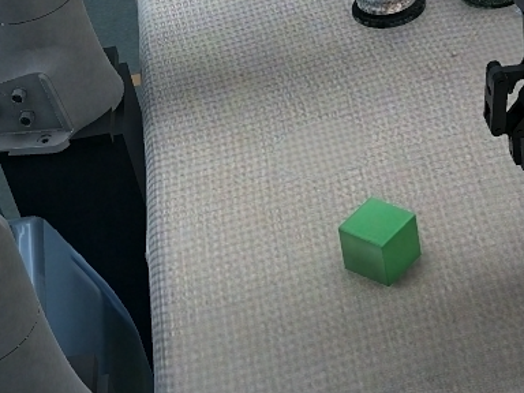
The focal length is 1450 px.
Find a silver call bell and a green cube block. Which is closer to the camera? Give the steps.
Silver call bell: pixel (380, 2), depth ≈ 161.9 cm
Green cube block: pixel (388, 253), depth ≈ 128.3 cm
Depths: 128.3 < 161.9
Closer to the camera: green cube block
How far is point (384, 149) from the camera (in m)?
1.459
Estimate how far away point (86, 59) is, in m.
1.548
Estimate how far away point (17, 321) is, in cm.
110.3
